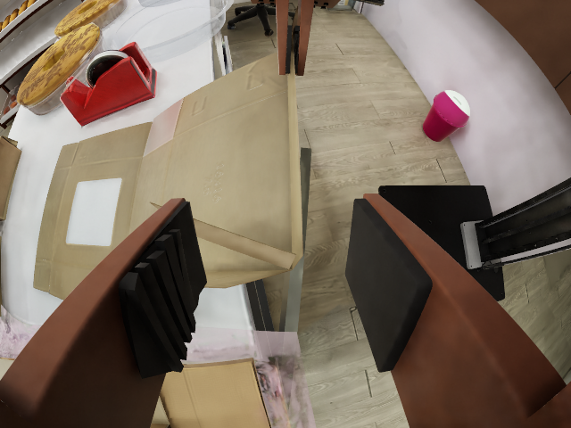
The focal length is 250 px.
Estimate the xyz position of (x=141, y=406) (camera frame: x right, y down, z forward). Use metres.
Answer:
(-0.025, 0.034, 0.030)

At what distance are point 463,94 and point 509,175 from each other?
535mm

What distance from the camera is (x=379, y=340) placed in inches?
1.72

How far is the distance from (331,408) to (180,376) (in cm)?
104.7

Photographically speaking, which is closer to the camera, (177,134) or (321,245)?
(177,134)

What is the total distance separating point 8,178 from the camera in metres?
0.289

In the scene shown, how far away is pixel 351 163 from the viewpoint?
1242 mm

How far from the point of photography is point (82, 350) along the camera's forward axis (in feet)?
0.068

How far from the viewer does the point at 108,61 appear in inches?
10.63

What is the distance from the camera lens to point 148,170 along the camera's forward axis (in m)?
0.293

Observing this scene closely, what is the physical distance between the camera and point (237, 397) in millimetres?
195

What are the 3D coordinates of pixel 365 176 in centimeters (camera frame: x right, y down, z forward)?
(40.7, -19.3, 122.2)

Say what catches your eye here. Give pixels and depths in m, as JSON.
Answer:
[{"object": "tape roll", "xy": [108, 58], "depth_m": 0.261}, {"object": "pink bin", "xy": [442, 127], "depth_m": 1.164}, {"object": "black office chair", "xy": [269, 31], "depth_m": 1.517}, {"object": "ring cake", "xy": [65, 56], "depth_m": 0.324}, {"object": "red tape dispenser", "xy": [126, 74], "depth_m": 0.287}]

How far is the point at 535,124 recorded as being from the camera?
671mm

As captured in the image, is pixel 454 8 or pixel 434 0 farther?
pixel 434 0

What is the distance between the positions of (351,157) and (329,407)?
1.237m

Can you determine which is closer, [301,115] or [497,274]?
[497,274]
